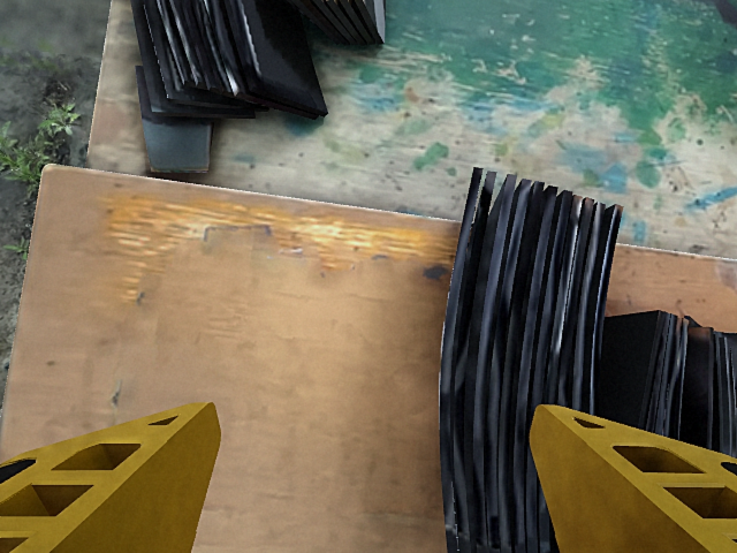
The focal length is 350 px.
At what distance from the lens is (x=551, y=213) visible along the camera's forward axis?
5.35 inches

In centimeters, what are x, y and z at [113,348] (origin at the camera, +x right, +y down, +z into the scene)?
(-11.5, 3.3, 15.7)

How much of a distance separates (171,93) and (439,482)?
8.71 inches

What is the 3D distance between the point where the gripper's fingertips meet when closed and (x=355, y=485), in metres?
0.09

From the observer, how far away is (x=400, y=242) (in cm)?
17.0

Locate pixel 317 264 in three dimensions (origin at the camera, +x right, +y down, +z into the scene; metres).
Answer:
(-0.025, -0.006, 0.167)

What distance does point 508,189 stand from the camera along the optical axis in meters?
0.13

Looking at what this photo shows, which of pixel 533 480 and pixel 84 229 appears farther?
pixel 84 229

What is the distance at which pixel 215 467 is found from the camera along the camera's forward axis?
0.16 meters

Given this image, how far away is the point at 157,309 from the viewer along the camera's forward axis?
6.30 inches

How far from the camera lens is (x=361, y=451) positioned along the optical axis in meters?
0.16

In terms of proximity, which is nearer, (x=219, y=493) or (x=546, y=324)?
(x=546, y=324)

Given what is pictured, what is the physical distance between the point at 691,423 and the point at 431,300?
11.1 centimetres

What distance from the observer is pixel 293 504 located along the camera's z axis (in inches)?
6.20

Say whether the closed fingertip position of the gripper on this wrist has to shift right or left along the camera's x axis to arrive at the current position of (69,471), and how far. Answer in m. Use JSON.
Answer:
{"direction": "left", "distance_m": 0.053}

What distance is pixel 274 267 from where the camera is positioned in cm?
16.5

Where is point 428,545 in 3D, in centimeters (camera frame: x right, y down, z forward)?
(2.8, 12.4, 16.0)

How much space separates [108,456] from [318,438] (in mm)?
102

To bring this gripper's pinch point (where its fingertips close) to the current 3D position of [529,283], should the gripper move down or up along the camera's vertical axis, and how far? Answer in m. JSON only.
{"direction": "up", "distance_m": 0.034}

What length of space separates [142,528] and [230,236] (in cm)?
12.4

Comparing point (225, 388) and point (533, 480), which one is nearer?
point (533, 480)

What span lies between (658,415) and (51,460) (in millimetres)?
181

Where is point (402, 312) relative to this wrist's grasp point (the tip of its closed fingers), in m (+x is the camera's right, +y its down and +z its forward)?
(0.014, -0.020, 0.075)

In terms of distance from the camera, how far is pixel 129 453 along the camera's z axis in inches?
2.77
